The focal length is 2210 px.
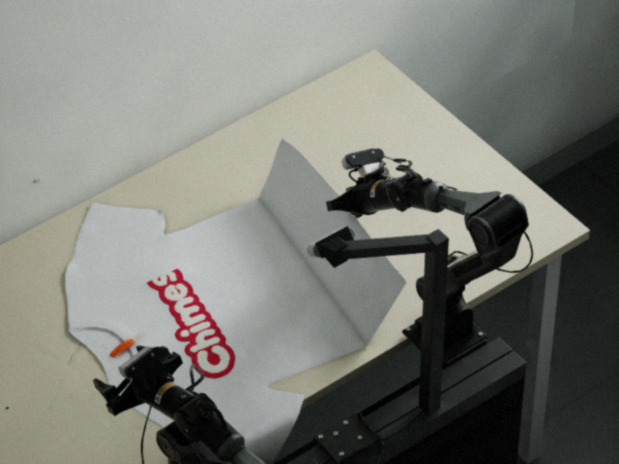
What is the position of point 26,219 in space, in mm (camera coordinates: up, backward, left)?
(25, -4505, 576)

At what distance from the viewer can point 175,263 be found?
14.580 feet

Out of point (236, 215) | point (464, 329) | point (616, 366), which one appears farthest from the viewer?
point (616, 366)

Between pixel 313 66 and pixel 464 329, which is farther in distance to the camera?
pixel 313 66

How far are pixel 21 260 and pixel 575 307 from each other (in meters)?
1.526

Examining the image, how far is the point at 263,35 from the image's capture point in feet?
15.184

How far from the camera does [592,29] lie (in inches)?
212.53

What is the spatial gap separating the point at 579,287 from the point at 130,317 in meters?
1.465

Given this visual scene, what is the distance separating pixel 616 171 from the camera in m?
5.685

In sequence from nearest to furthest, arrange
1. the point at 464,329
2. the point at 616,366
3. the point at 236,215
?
the point at 464,329 → the point at 236,215 → the point at 616,366

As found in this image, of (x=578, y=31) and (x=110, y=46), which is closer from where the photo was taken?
(x=110, y=46)

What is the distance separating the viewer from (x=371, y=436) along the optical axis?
4134 millimetres

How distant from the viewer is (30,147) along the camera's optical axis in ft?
14.379

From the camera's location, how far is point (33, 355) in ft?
14.088

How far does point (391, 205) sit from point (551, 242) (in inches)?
18.64

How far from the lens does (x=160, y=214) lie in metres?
4.537

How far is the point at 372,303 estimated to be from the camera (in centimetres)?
429.0

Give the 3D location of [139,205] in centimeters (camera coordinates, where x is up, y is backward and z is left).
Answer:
(5.4, -457.0, 35.2)

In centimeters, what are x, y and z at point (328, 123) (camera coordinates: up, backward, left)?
(23.2, -473.3, -4.0)

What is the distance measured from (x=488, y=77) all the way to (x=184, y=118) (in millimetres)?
925

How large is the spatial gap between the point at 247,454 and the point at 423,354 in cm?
43.9

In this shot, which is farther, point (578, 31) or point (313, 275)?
point (578, 31)

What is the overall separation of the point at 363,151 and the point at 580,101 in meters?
1.458
